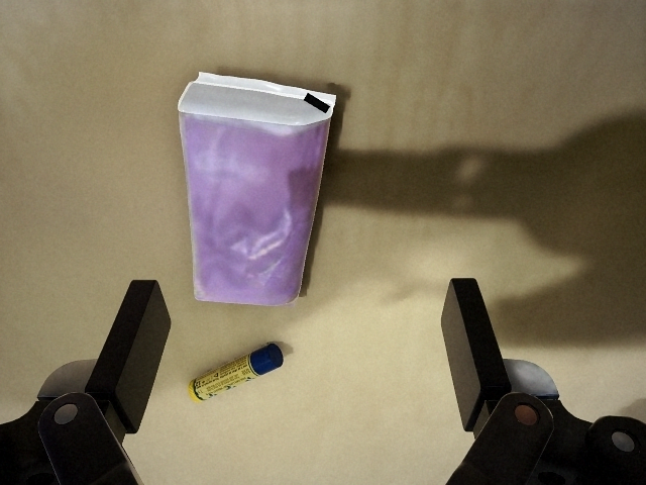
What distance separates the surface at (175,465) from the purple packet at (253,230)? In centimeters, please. roughly 28.8 centimetres
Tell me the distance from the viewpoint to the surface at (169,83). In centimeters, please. roughly 18.9 centimetres
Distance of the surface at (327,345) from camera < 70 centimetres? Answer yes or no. yes
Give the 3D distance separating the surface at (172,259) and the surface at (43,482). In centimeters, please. roughly 15.1 centimetres
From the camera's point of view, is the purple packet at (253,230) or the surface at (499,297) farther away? the surface at (499,297)
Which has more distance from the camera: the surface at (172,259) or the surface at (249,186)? the surface at (172,259)
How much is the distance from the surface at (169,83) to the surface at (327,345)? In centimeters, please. roughly 18.1 centimetres
